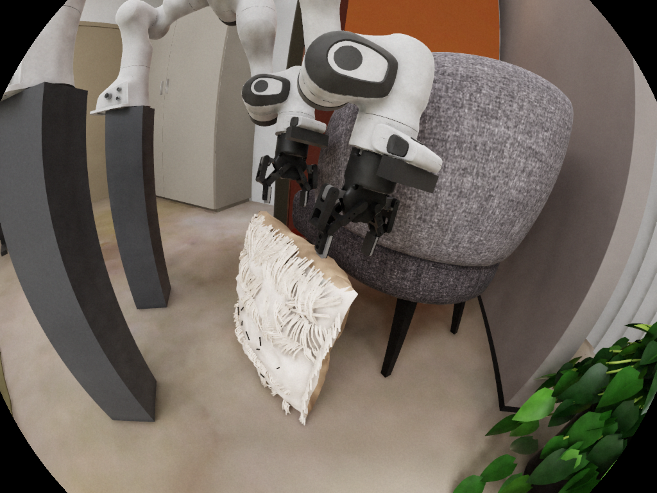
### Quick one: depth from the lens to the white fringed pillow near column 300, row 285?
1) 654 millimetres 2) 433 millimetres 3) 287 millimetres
2

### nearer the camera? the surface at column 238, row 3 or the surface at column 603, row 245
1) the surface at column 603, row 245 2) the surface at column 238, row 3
1

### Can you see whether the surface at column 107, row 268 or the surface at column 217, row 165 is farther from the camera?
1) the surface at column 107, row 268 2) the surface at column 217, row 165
2

